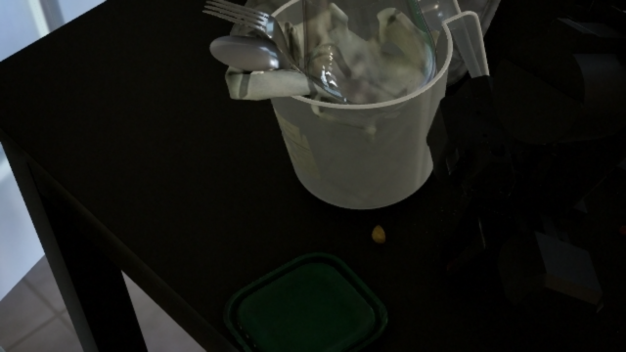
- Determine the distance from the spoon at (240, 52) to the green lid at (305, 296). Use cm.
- Around 17.2 centimetres.
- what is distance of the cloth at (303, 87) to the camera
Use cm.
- Around 79.0 centimetres.
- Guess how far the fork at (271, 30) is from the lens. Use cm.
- Around 83.4 centimetres.
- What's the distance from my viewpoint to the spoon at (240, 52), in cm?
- Around 80.7 centimetres.
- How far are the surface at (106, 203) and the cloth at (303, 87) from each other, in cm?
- Around 20.8 centimetres.
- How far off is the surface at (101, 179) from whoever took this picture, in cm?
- Around 93.0 centimetres.
